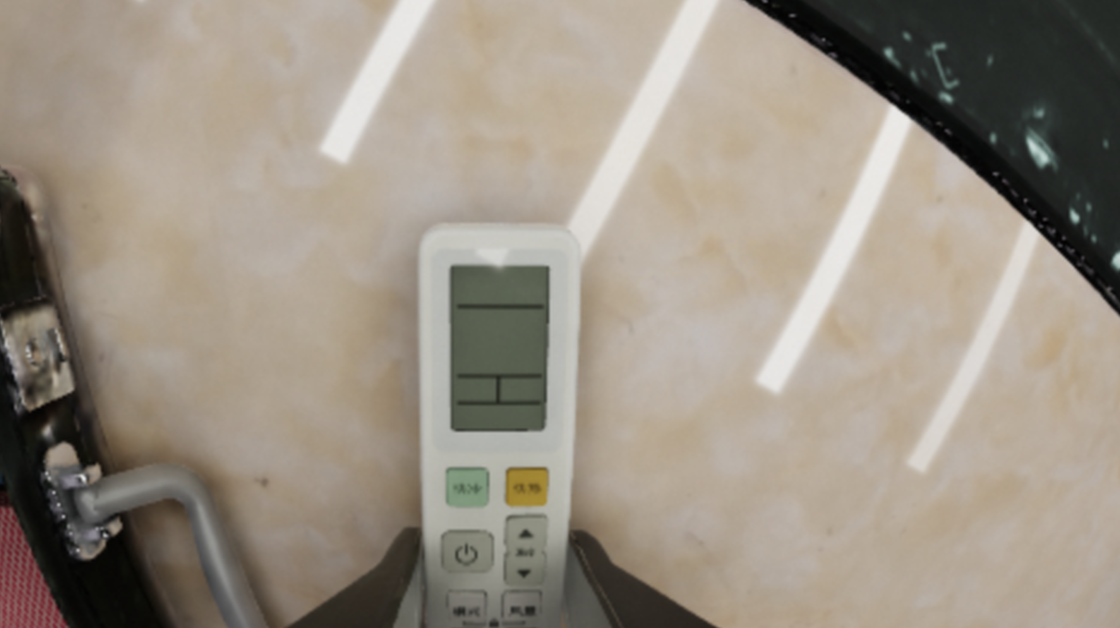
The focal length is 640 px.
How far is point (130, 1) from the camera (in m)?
0.163
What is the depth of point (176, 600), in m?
0.179
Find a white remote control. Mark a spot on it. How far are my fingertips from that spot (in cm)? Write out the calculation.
Where the fingertips would meet: at (493, 578), depth ≈ 15.6 cm
White remote control: at (476, 442), depth ≈ 14.0 cm
Ahead = object depth - fingertip depth = 14.0 - 15.6 = -1.6 cm
Right of the fingertips ≈ -0.5 cm
Down from the fingertips ≈ -4.5 cm
Total distance = sqrt(ahead^2 + right^2 + down^2) = sqrt((-1.6)^2 + (-0.5)^2 + (-4.5)^2) = 4.8 cm
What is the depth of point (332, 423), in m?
0.170
